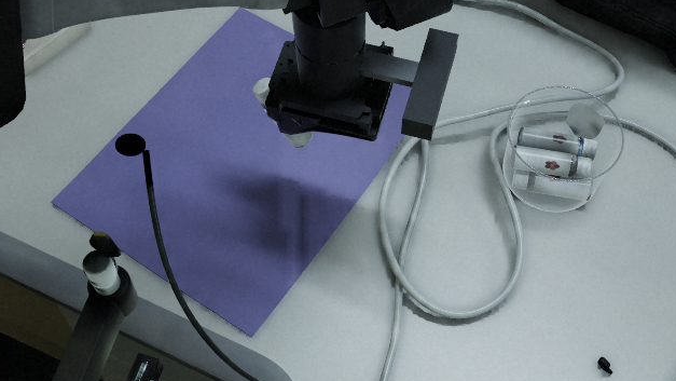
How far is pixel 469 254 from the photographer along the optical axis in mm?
909

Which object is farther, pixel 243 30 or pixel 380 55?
pixel 243 30

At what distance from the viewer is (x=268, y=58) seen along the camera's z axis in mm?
1033

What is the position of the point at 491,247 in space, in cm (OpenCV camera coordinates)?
(15.3, 5.7, 91.3)

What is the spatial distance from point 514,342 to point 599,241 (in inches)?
5.69

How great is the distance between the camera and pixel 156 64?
1032mm

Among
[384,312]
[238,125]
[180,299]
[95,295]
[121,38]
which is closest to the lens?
[180,299]

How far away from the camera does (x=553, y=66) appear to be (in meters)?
1.032

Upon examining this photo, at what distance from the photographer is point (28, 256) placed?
2.981 feet

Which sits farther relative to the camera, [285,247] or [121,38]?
[121,38]

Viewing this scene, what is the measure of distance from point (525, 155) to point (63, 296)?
1.567ft

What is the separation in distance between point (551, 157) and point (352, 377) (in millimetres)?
295

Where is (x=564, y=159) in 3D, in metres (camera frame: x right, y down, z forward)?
(0.225, -0.031, 0.910)

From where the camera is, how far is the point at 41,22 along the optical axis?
0.556m

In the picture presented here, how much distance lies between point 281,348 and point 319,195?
16.8 centimetres

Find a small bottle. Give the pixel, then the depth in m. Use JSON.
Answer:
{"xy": [589, 150], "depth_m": 0.920}

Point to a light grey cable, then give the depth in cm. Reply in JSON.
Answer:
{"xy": [422, 189], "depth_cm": 93.6}

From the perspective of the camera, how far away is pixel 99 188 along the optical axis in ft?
3.098

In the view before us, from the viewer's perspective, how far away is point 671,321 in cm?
87.3

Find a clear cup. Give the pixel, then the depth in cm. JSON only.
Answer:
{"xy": [551, 112], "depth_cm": 95.3}
